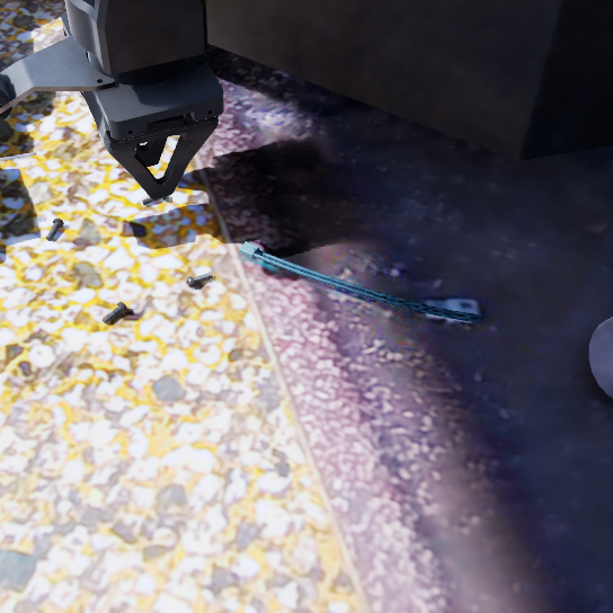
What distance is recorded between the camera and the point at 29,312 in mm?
549

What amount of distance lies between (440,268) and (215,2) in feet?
0.767

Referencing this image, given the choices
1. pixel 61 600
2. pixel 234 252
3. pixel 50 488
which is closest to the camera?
pixel 61 600

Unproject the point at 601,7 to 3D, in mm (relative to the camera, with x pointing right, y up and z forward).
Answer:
(162, 165, 505)

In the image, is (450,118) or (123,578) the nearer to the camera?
(123,578)

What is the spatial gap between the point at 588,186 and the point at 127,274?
318 mm

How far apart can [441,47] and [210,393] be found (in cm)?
24.7

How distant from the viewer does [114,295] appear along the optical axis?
560 millimetres

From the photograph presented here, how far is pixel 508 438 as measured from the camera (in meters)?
0.505

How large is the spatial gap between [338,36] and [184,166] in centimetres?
12.9

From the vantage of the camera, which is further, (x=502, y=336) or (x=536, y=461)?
(x=502, y=336)

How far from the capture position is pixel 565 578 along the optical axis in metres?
0.455

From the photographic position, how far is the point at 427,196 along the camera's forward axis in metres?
0.624

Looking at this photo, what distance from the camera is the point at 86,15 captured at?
1.543 feet

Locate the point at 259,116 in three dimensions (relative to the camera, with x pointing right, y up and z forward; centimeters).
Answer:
(-3.4, 13.7, 67.0)

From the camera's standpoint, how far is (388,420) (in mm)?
510

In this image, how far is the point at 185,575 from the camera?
0.451 m
